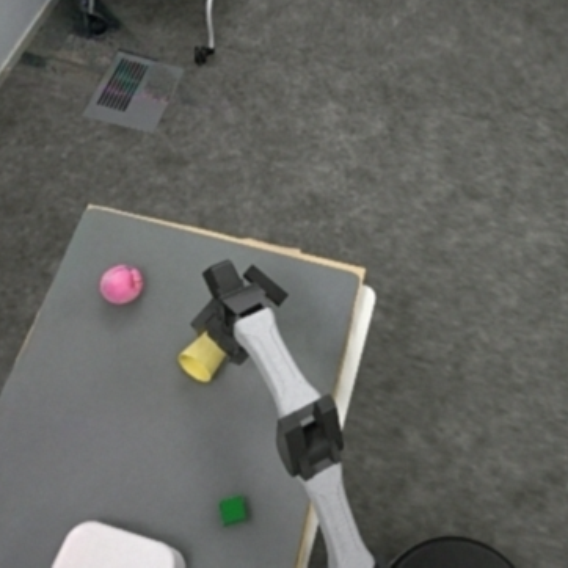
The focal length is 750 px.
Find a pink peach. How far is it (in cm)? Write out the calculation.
Pixel: (121, 287)
Edges: (106, 298), (135, 269)
Apparent size = √((135 − 106)² + (298 − 269)²) = 41 px
Real size ≈ 7.8 cm
Distance = focal length × real size ÷ apparent size = 750 × 7.8 ÷ 41 = 142.7 cm
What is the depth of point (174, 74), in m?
2.865
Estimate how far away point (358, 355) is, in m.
1.629
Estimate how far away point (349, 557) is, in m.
1.200
